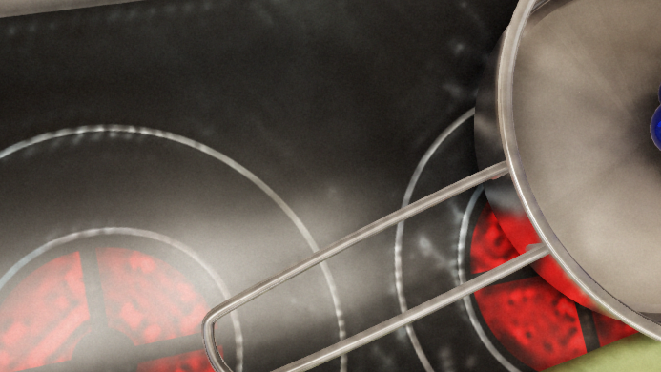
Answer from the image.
Q: camera to pixel x=470, y=353 distance pls
A: The depth is 5.9 inches.
Q: What distance separates pixel x=481, y=209 from pixel x=470, y=353?
A: approx 1.4 inches
Q: how far away is pixel x=437, y=143 from pixel x=232, y=80
A: 2.1 inches or so.
Q: Work out how far pixel x=190, y=132 is from the camera's viewpoint.
A: Pixel x=190, y=132 sits about 5.8 inches away.
Q: Guess how far pixel x=437, y=143 is from the lens.
A: Roughly 6.2 inches.
Q: Pixel x=232, y=80 closer than 10 inches to the lens?
A: yes
